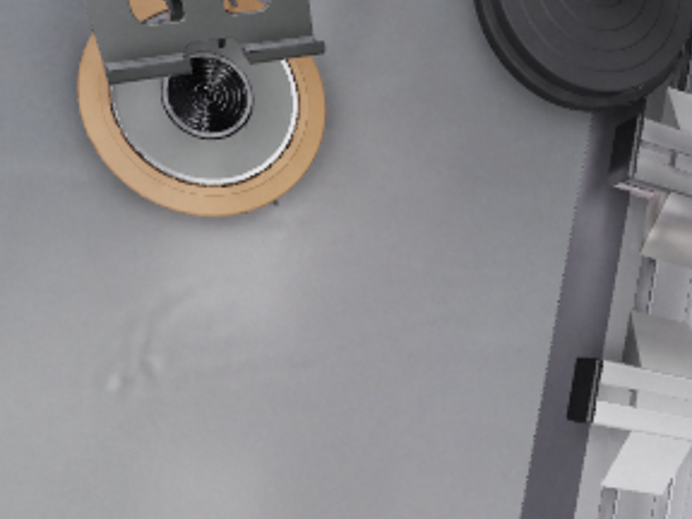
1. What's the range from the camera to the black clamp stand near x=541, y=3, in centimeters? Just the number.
36.4
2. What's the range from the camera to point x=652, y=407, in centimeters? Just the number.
35.6
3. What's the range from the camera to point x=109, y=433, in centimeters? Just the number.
33.4
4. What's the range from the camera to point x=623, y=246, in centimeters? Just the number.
38.5
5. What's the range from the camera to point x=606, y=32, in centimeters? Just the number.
36.8
